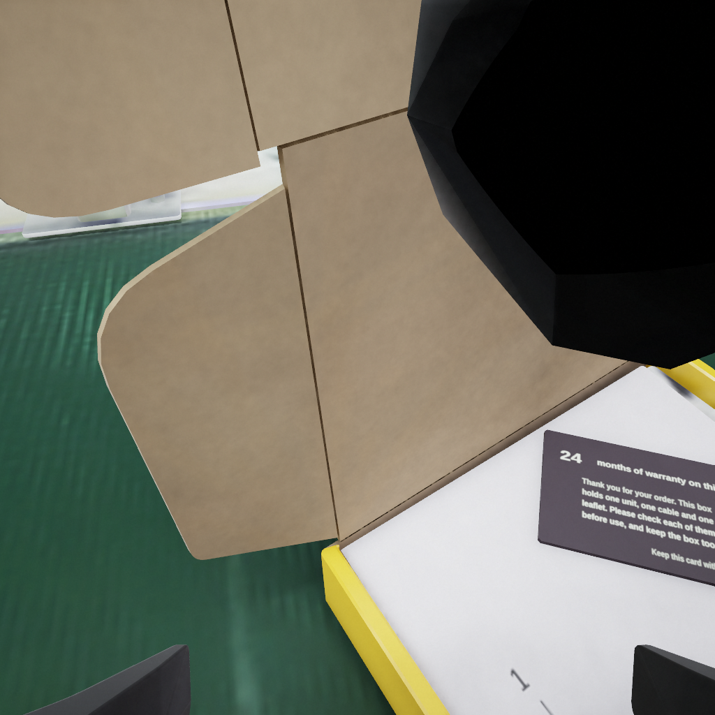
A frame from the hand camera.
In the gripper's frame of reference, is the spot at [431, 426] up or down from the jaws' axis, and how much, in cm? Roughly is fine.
Up by 3 centimetres
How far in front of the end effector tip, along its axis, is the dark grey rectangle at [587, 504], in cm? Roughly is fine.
Approx. 11 centimetres
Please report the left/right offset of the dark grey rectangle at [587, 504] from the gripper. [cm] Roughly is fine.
Right by 8 centimetres
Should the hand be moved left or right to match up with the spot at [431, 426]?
Right
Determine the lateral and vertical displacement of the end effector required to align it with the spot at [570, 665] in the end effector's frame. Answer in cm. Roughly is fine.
Right by 6 centimetres / down by 5 centimetres
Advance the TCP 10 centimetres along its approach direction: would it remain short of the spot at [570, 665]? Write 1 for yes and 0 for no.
0
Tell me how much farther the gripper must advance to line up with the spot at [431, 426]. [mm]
Approx. 91 millimetres
